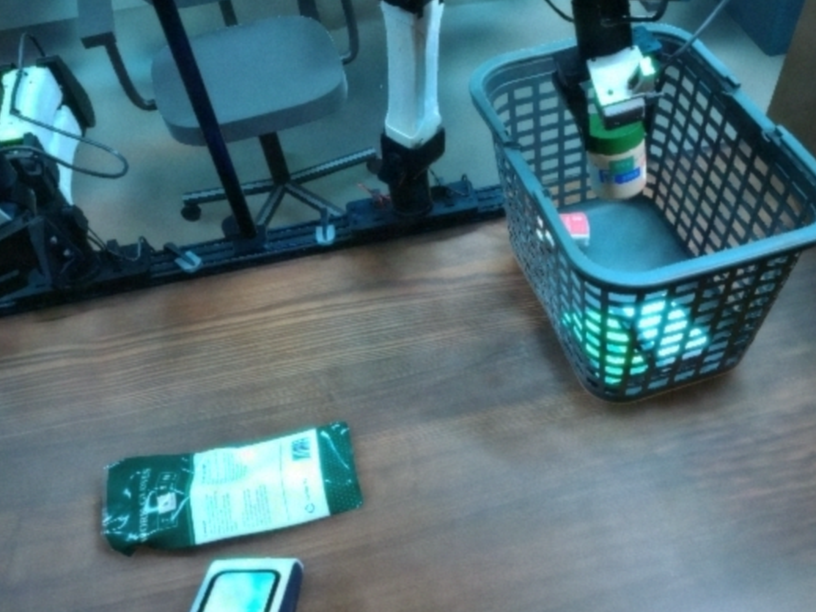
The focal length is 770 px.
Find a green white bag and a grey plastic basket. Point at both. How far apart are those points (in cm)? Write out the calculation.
Green white bag: pixel (156, 508), depth ≈ 89.9 cm
Grey plastic basket: pixel (637, 250), depth ≈ 111.9 cm
Difference in the image plane ≈ 69.5 cm
Depth difference = 111.9 - 89.9 = 22.0 cm
Straight-line distance = √(difference in the image plane² + depth difference²) = √(69.5² + 22.0²) = 72.9 cm
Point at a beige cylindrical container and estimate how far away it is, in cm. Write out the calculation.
Pixel: (612, 181)
Edge pixels: (589, 178), (645, 166)
Span in the image = √((645 - 589)² + (178 - 166)²) = 57 px
Physical span ≈ 6.5 cm
Distance = focal length · physical span / span in the image = 770 · 6.5 / 57 = 87.8 cm
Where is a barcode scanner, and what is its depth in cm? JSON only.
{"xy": [269, 589], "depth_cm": 81.1}
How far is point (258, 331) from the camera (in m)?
1.101
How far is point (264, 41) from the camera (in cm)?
207.8
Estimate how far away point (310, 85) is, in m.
1.940
